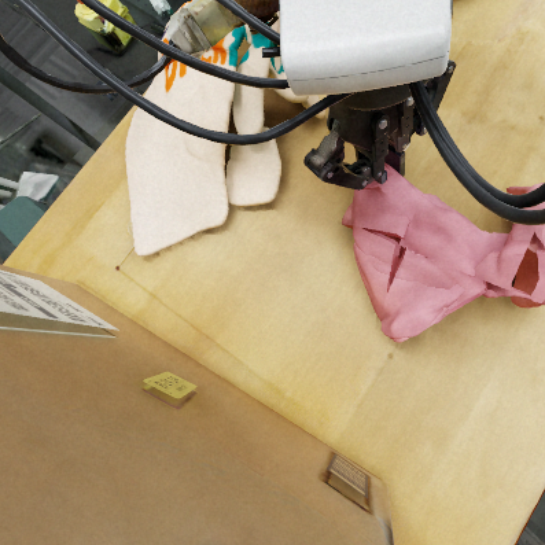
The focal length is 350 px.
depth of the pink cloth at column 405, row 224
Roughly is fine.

Around 11 inches.

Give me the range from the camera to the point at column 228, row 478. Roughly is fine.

Roughly 7 inches.

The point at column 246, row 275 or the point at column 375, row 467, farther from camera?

It's the point at column 246, row 275.

